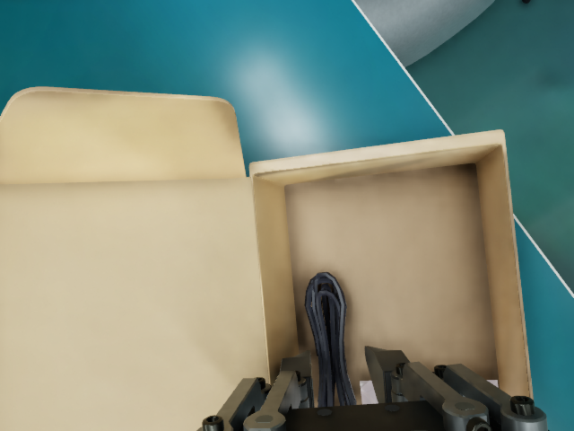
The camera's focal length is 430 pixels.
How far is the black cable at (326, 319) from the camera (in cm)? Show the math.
True span ≈ 6.3 cm
Endpoints: (322, 272), (334, 393)
Span in pixels = sqrt((334 - 322)^2 + (393 - 272)^2) = 122 px
Depth = focal length * true span / span in pixels = 430 * 6.3 / 122 = 22.2 cm
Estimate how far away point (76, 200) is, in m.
0.153
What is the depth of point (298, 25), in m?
0.237
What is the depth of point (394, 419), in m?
0.121
